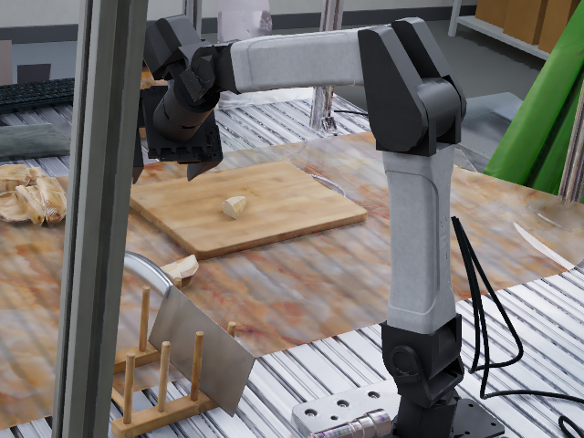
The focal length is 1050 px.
Q1. Depth-wise, the wooden cutting board near <195, 221> or the wooden rack near <130, 359>: which comes first?
A1. wooden rack

Q2. Depth-wise, the surface at <361, 234> or the surface at <235, 302>: which comes first?
A2. surface at <235, 302>

Q3. Depth-wise, the surface at <297, 90> or the surface at <84, 130>: which comes first?
A3. surface at <84, 130>

Q4. Depth-wise, the surface at <208, 432> or the surface at <271, 109>: which comes first?
A4. surface at <208, 432>

Q5. Is the surface at <480, 182> more distant from the camera than 120 cm? Answer yes or no.
A5. yes

Q6. I need the actual distance from the wooden cutting board near <195, 221> to the wooden rack near <130, 359>, not the on-screen one. In cm, please.
A6. 53

